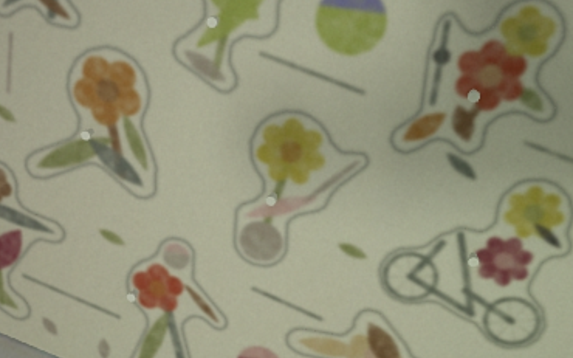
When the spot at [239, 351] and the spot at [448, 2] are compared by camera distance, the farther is the spot at [239, 351].
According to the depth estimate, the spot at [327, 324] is 37.1 centimetres from the camera.
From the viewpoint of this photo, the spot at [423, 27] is 32.2 centimetres away.
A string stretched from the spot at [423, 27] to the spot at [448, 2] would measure 1.2 centimetres.
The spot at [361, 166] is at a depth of 34.4 centimetres.
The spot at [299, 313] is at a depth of 37.1 centimetres.
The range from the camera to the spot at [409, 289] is 35.8 centimetres.
